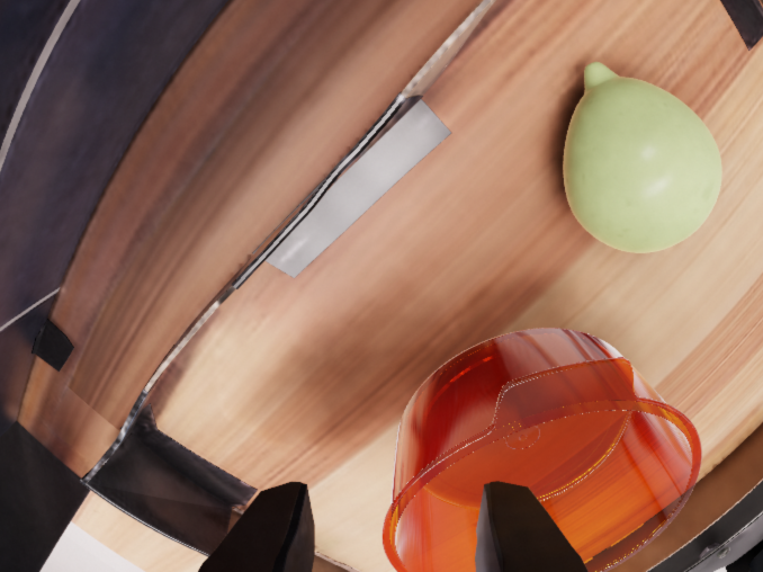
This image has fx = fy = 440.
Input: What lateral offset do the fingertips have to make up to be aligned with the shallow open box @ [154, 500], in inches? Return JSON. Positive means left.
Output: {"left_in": 3}
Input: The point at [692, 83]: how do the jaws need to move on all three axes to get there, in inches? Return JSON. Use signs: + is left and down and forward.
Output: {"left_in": -3, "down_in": -4, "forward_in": 1}
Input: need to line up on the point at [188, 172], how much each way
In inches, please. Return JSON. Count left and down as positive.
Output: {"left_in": 2, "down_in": -3}
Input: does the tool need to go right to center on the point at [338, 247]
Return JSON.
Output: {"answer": false}
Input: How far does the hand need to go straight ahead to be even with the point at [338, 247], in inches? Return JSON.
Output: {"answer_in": 1}
